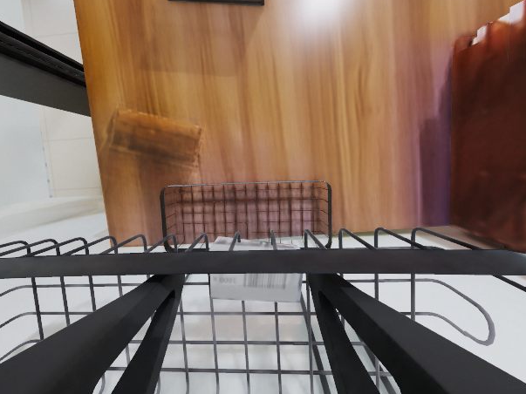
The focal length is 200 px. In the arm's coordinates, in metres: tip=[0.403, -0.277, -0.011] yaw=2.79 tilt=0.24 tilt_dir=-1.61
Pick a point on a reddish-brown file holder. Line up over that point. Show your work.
Reddish-brown file holder: pixel (501, 127)
Going straight down, the gripper lands at: (247, 261)
Gap right in the image ≈ 0.344 m
Gap up in the image ≈ 0.106 m
Image right, in the arm's axes = (cos(yaw), sin(yaw)) = (cos(2.79), sin(2.79)) = (-0.939, 0.344)
Image up, in the arm's axes = (-sin(yaw), cos(yaw)) = (-0.344, -0.939)
Move = gap right × image right + gap up × image up = 0.344 × (-0.939, 0.344) + 0.106 × (-0.344, -0.939) = (-0.359, 0.019) m
Target = tip + move = (0.403, -0.277) + (-0.359, 0.019) = (0.044, -0.258) m
Length of the move = √((-0.359)² + 0.019²) = 0.360 m
Lined up already (within 0.02 m)? 0.360 ≥ 0.02, so no
